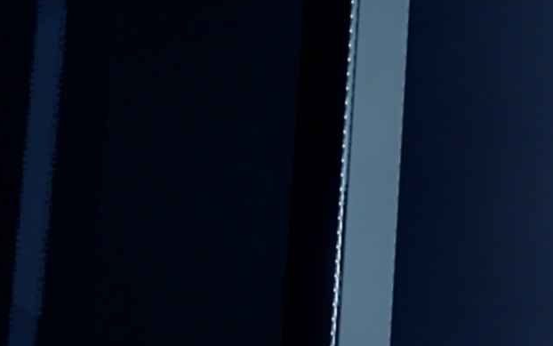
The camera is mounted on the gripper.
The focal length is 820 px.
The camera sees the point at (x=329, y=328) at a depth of 0.12 m.
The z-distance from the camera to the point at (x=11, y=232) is 0.14 m.
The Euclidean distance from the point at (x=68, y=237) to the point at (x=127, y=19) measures 0.04 m.
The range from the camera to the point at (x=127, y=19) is 0.16 m.
